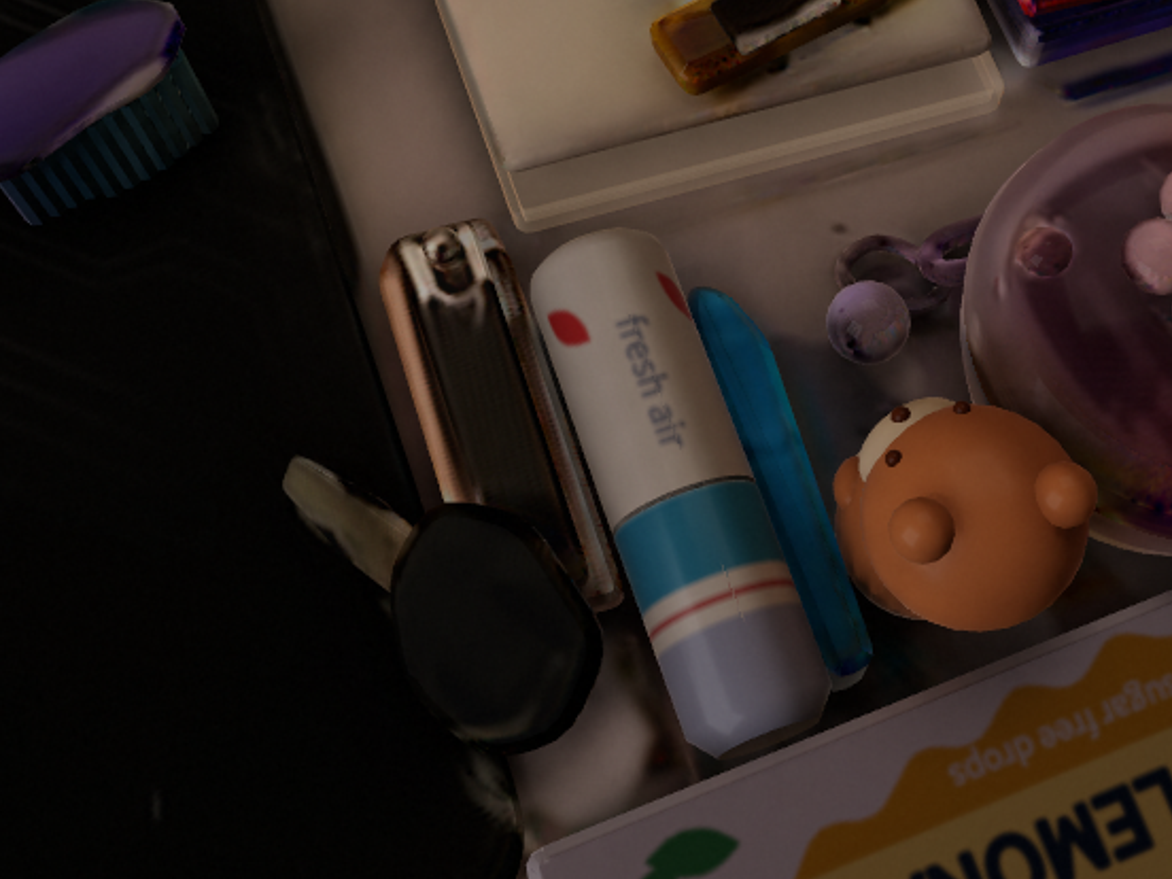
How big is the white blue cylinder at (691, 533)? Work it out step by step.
True size ≈ 6.2 cm
Opposite edges: (580, 236), (771, 745)
Apparent size = √((771 - 580)² + (745 - 236)²) = 544 px
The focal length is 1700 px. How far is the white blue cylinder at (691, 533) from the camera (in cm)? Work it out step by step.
Distance = focal length × true size / apparent size = 1700 × 6.2 / 544 = 19.4 cm
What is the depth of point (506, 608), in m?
0.187
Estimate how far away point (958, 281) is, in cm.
20.8
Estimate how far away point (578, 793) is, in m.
0.192
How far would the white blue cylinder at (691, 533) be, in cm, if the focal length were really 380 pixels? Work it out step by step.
Distance = focal length × true size / apparent size = 380 × 6.2 / 544 = 4.3 cm
